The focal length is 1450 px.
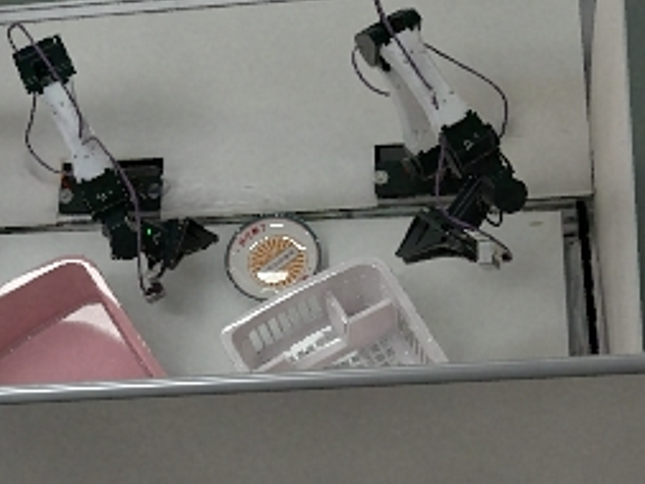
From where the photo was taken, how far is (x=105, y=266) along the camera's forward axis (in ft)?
8.940

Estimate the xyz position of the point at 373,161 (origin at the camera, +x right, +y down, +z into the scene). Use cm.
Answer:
(9.6, -15.1, 275.4)

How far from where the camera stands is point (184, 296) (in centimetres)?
267.7

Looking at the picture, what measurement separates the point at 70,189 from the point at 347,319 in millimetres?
645

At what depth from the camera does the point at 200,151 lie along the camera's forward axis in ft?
9.217

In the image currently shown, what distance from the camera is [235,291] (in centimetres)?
266.9

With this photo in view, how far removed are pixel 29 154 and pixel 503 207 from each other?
103.5 centimetres

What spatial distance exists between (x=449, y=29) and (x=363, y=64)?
0.184 metres

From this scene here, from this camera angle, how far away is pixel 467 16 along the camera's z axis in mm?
2875

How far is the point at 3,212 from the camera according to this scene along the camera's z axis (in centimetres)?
280.0

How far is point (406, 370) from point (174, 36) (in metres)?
1.800

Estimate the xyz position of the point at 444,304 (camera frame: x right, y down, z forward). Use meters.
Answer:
(0.219, 0.112, 2.609)

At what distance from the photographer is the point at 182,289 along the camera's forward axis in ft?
8.807

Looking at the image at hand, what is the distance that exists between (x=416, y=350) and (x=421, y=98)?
1.571 ft

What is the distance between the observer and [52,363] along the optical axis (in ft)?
8.671

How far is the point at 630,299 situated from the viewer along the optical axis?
2.093 m

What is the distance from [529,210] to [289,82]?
536 mm

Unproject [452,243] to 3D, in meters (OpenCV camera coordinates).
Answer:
(0.208, 0.002, 2.340)
